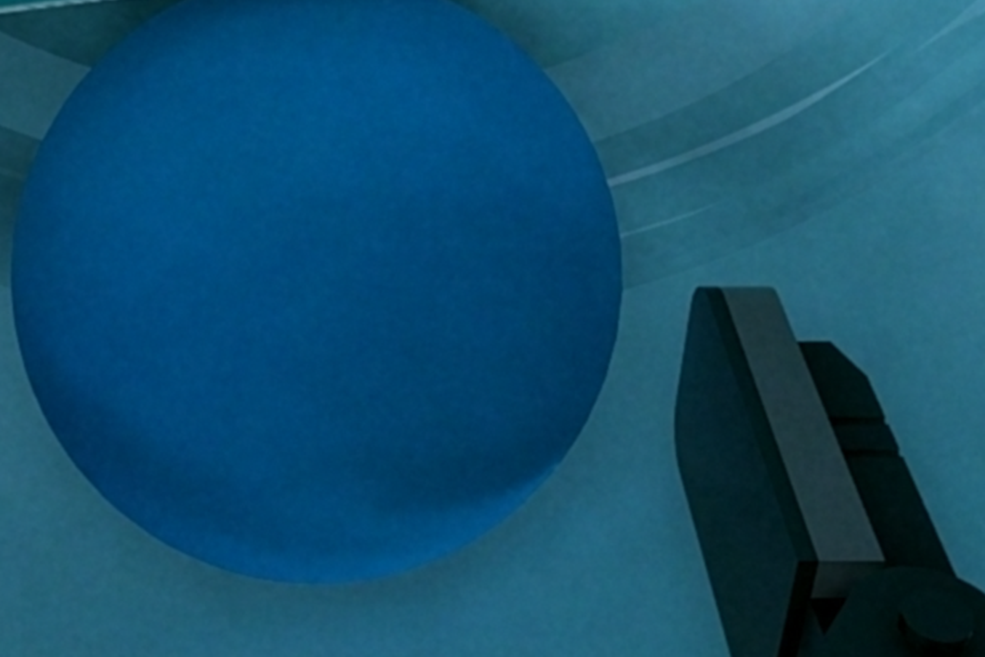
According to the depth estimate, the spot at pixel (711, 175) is 20 centimeters from the camera.
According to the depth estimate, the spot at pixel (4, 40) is 19 centimeters from the camera.
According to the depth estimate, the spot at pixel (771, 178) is 20 centimeters from the camera.
